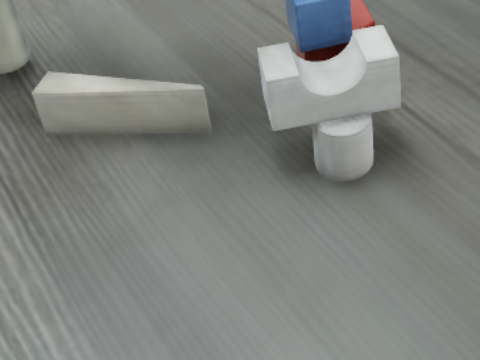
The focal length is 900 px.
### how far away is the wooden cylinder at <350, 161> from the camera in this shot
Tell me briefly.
Roughly 42.5 cm from the viewpoint.

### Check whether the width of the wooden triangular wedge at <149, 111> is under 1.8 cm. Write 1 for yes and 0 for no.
0

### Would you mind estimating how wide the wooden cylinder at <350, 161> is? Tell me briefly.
That'd be about 2.8 cm.

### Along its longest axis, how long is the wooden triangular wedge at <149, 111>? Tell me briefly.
I'd put the wooden triangular wedge at <149, 111> at 9.1 cm.

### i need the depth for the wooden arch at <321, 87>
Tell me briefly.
Somewhere near 41.7 cm.

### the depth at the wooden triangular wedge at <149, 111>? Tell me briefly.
It's 46.6 cm away.

